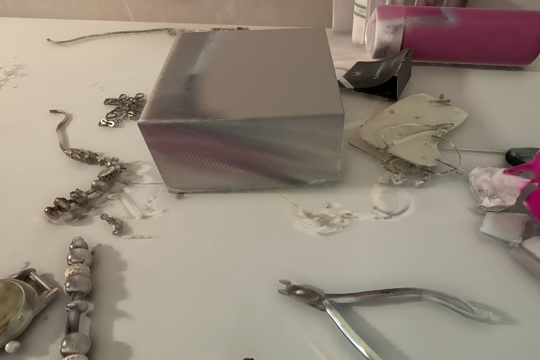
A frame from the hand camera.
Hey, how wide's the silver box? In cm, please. ~11.7 centimetres.
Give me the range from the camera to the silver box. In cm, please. ~19.7 centimetres.
